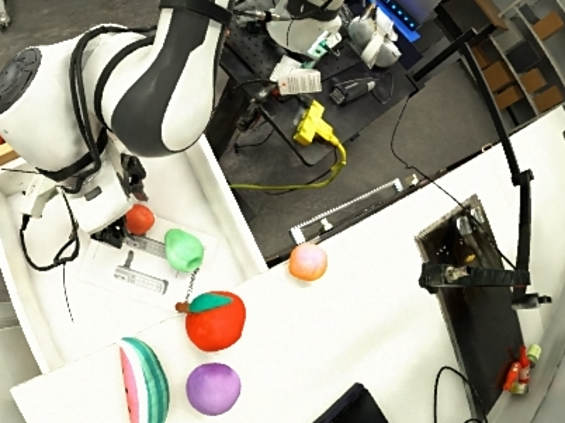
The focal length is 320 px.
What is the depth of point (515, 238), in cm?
72.0
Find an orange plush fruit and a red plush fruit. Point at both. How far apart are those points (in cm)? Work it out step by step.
Orange plush fruit: at (309, 263), depth: about 42.6 cm
Red plush fruit: at (225, 316), depth: about 34.0 cm
Gap across the image: about 11.6 cm
Depth gap = 42.6 - 34.0 = 8.6 cm
Distance = sqrt(gap across the image^2 + depth gap^2) = sqrt(11.6^2 + 8.6^2) = 14.4 cm
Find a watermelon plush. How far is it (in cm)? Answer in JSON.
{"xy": [148, 392], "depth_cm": 31.8}
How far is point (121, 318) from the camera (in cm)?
50.9
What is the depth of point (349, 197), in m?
1.636
